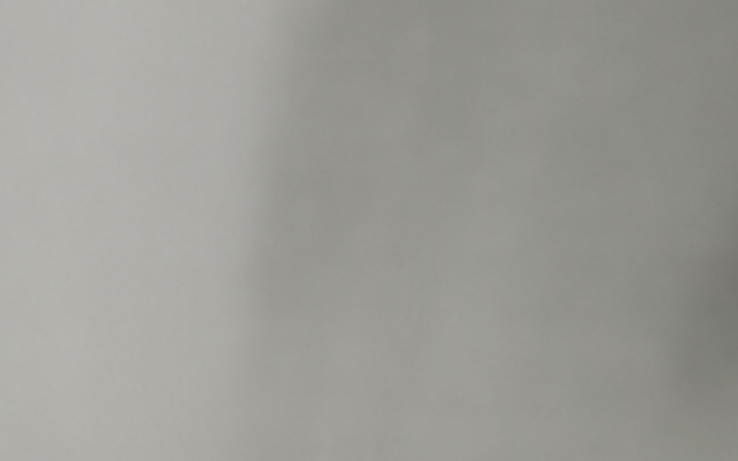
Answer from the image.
Looking through the camera, the spot at pixel (672, 40) is about 16 centimetres away.
Looking through the camera, the spot at pixel (674, 368) is about 20 centimetres away.
Looking through the camera, the spot at pixel (555, 374) is about 20 centimetres away.
Looking through the camera, the spot at pixel (177, 118) is about 17 centimetres away.
Looking through the camera, the spot at pixel (99, 191) is about 19 centimetres away.
